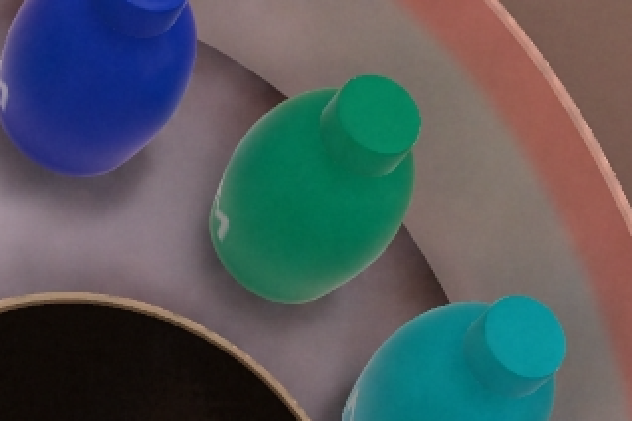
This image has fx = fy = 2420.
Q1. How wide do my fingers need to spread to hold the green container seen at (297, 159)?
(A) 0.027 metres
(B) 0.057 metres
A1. (A)

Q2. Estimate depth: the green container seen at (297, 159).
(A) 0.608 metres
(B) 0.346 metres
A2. (B)

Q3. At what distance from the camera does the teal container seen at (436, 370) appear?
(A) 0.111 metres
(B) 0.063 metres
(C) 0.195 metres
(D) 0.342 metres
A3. (D)

